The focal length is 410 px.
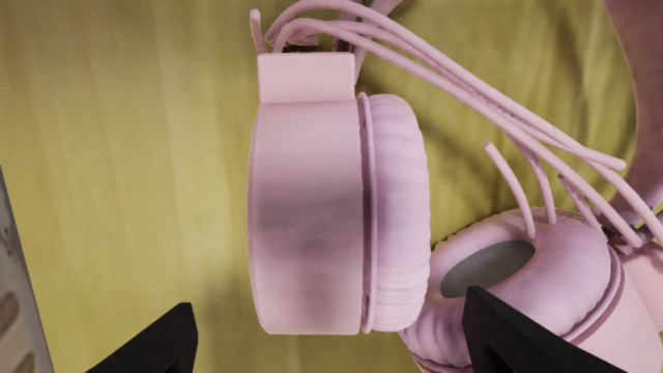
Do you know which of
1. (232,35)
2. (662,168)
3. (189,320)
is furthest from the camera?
(232,35)

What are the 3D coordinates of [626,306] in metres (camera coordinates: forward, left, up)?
(0.135, -0.097, -0.039)

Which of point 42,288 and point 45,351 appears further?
point 45,351

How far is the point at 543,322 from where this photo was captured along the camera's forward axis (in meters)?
0.127

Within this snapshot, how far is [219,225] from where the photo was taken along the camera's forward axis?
0.678 ft

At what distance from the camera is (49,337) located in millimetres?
222

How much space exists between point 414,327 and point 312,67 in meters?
0.101

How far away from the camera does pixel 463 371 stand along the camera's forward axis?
139 mm

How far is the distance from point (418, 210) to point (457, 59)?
101mm

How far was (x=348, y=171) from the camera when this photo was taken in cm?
11.5

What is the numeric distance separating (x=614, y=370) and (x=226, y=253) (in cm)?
17.5

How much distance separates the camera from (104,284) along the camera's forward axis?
21.4 cm

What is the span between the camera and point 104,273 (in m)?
0.212

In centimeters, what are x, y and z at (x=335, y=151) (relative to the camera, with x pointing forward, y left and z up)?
(11.8, -0.1, 1.0)

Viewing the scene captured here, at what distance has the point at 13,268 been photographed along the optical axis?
222mm

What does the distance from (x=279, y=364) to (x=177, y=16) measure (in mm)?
186

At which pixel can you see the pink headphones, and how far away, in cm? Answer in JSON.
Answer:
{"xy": [356, 168], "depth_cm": 11.6}

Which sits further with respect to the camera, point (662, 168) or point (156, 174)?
point (156, 174)
